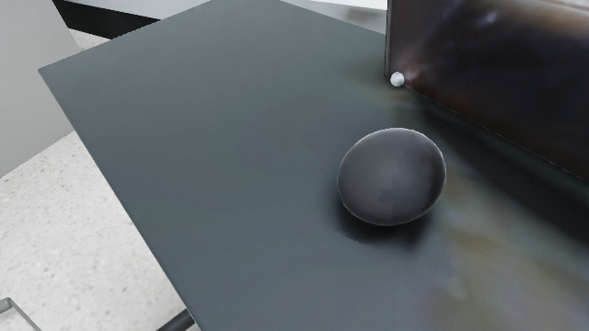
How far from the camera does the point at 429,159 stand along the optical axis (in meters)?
0.20

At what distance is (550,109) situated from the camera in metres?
0.22

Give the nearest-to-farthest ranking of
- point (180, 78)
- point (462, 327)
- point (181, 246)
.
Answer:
point (462, 327)
point (181, 246)
point (180, 78)

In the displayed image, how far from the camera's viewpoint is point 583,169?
21.6 cm

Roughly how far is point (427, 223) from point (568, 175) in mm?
94

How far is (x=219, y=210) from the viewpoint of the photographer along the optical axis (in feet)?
0.80

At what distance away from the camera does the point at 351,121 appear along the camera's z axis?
0.29 m

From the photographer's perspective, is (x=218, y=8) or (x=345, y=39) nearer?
(x=345, y=39)

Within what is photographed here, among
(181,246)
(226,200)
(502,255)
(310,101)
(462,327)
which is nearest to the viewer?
(462,327)

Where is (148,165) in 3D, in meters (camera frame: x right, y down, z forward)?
(-0.113, 0.000, 0.287)

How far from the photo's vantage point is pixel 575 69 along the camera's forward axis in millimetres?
195

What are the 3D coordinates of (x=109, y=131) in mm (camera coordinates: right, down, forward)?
(-164, -31, 328)

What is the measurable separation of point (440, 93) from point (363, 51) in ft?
0.36

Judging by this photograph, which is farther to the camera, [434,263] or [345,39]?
[345,39]

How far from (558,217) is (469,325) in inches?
3.38

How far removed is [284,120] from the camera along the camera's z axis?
11.91 inches

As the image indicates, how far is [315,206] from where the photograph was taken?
23.4cm

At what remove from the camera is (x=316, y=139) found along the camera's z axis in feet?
0.92

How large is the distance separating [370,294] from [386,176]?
6.1 centimetres

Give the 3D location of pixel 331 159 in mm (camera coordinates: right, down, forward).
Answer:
(26, -4, 262)

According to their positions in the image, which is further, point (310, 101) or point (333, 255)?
point (310, 101)

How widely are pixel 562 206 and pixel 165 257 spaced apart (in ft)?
0.76

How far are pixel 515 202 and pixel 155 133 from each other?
27.1 centimetres
